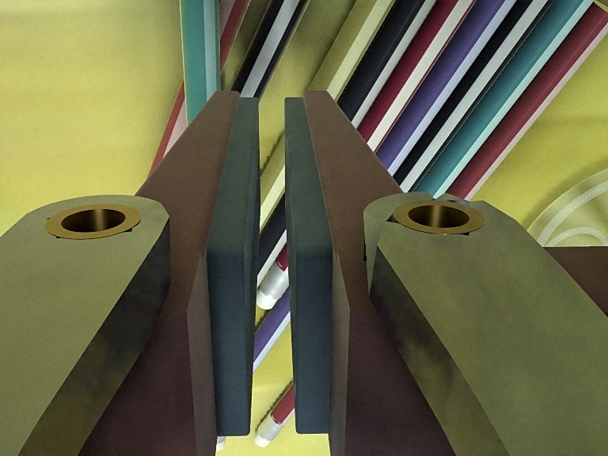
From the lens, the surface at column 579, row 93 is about 16.1 centimetres away.
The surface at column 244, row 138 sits 8.4 centimetres from the camera.
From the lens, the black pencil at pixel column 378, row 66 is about 14.3 centimetres away.
